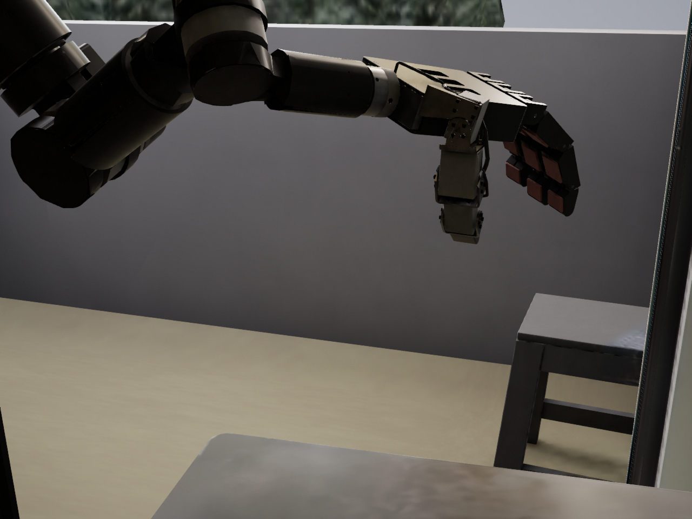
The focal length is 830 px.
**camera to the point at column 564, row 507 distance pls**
Approx. 2.8 ft.

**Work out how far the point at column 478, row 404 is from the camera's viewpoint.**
Approx. 8.1 ft.

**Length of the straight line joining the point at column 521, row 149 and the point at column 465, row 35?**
Approx. 5.1 ft.

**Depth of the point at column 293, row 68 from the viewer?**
Approx. 2.2 ft.

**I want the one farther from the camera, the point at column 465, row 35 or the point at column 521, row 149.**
The point at column 465, row 35.

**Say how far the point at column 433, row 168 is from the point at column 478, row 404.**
Approx. 2.4 ft.

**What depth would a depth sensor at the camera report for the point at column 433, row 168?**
Approx. 8.4 ft.

